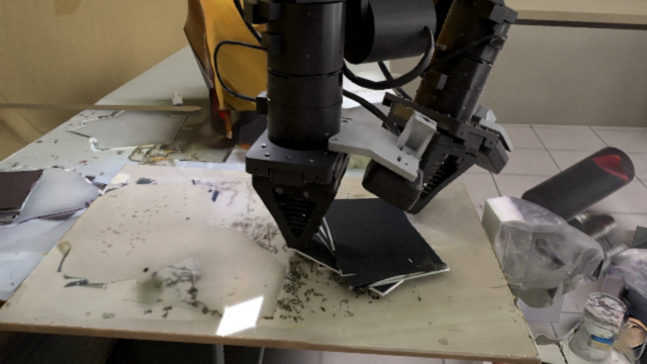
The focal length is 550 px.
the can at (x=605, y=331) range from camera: 1367 mm
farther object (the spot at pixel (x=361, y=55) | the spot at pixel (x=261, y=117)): the spot at pixel (x=261, y=117)
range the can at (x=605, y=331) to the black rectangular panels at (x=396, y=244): 1139 mm
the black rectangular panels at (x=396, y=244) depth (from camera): 473 mm
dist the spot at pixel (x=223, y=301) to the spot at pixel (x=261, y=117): 349 mm
